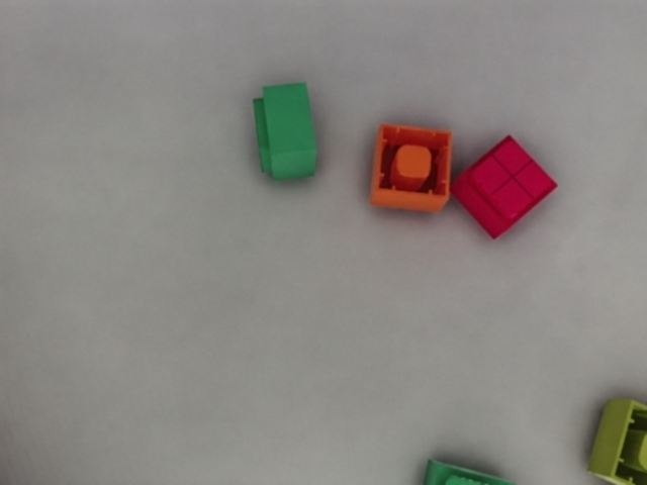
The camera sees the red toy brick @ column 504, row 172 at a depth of 25.8 cm.
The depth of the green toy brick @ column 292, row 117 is 25.1 cm.
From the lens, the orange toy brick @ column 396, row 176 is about 26.1 cm away.
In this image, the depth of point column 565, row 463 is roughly 25.3 cm.
